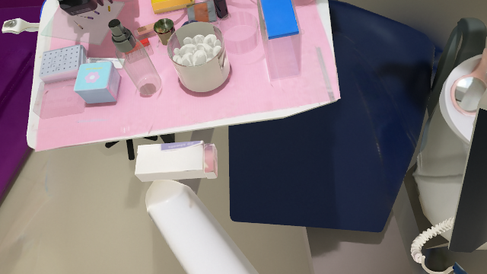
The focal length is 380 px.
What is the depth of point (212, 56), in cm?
50.2
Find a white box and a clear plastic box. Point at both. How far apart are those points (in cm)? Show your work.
White box: at (202, 164), depth ~ 48.4 cm
Clear plastic box: at (54, 104), depth ~ 51.5 cm
Difference across the image ~ 22.0 cm
Depth difference = 51.5 - 48.4 = 3.1 cm
Straight-line distance = sqrt(difference across the image**2 + depth difference**2) = sqrt(22.0**2 + 3.1**2) = 22.2 cm
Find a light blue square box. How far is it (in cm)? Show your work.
Pixel: (95, 87)
Edge pixels: (74, 84), (120, 80)
Apparent size = sqrt((120 - 74)**2 + (84 - 80)**2) = 46 px
Physical size ~ 6.1 cm
Distance from the camera = focal length * physical size / apparent size = 380 * 6.1 / 46 = 50.4 cm
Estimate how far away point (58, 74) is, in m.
0.549
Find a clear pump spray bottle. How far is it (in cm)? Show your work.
Pixel: (130, 59)
Edge pixels: (127, 74), (151, 61)
Apparent size = sqrt((151 - 127)**2 + (74 - 61)**2) = 27 px
Physical size ~ 3.4 cm
Distance from the camera = focal length * physical size / apparent size = 380 * 3.4 / 27 = 47.9 cm
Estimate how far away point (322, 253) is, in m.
1.033
